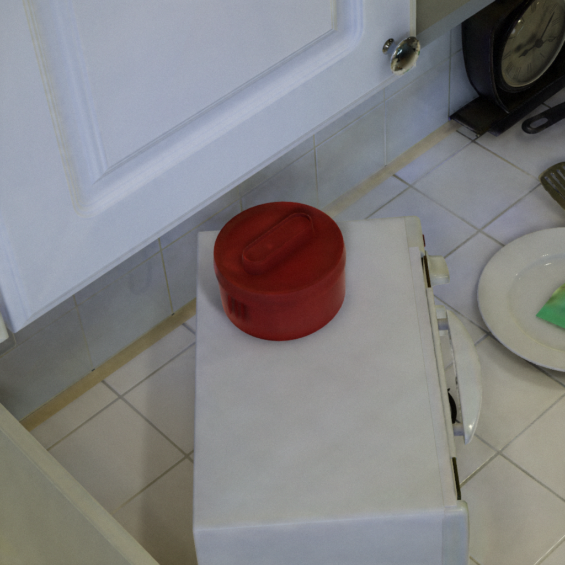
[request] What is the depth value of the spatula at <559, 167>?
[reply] 163 centimetres.
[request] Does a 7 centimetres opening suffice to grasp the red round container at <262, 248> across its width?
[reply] No.
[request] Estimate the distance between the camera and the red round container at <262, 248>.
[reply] 123 centimetres.
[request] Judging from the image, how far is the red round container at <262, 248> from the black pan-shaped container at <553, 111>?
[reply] 59 centimetres.
